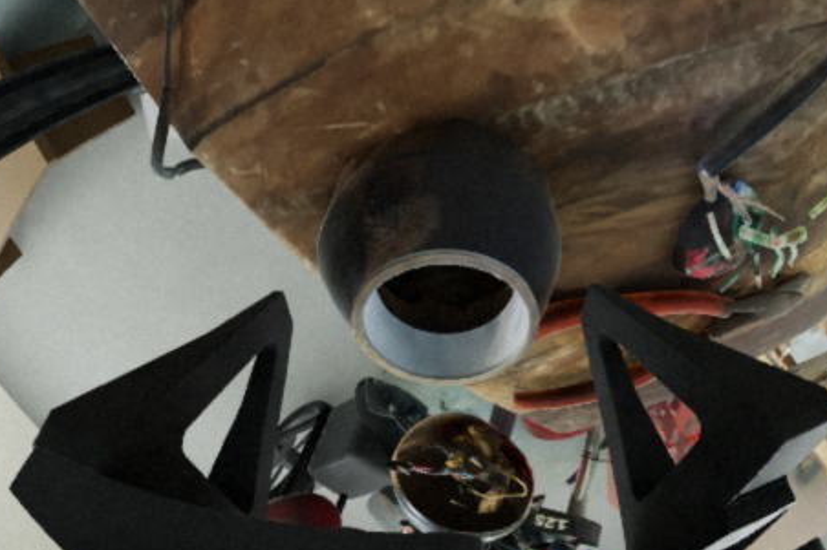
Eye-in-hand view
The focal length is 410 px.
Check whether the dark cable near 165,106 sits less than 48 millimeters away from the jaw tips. No.
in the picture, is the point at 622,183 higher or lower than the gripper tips In the picture, the point at 622,183 appears higher than the gripper tips.
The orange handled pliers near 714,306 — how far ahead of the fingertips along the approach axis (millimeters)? 28 millimeters in the pointing direction.
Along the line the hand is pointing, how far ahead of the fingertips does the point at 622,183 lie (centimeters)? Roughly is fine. The point at 622,183: 4 centimeters.
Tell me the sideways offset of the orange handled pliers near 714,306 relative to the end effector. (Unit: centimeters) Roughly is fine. About 13 centimeters right.
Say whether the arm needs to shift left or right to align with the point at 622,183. Right, I think.
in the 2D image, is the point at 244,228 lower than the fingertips No.
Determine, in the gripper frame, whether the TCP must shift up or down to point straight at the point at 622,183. It's up.
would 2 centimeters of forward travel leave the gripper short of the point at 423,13 Yes.
